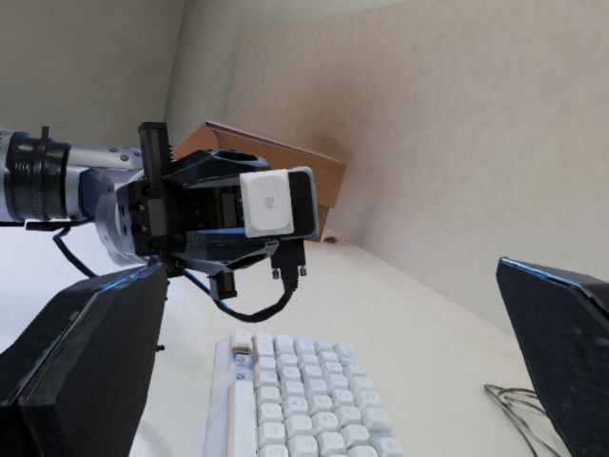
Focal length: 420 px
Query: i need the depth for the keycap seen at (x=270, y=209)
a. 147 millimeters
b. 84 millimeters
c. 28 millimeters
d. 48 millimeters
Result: a. 147 millimeters
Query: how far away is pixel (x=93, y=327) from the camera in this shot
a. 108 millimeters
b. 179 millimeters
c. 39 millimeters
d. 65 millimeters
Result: d. 65 millimeters
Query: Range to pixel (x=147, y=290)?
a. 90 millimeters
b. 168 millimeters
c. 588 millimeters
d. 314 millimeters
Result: a. 90 millimeters
